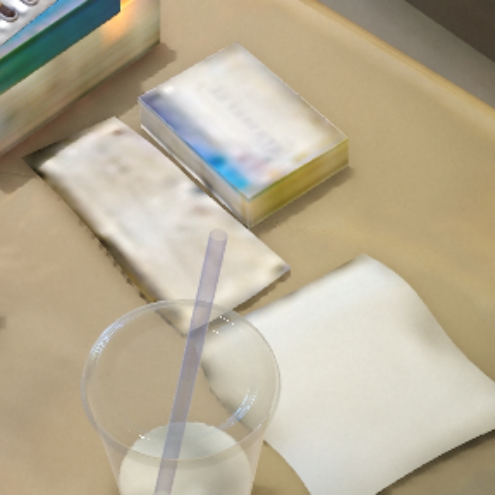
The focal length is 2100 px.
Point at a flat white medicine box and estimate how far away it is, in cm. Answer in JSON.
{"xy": [229, 143], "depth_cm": 117.1}
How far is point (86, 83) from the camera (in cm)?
122.1
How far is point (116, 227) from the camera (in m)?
1.158
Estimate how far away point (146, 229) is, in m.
1.158
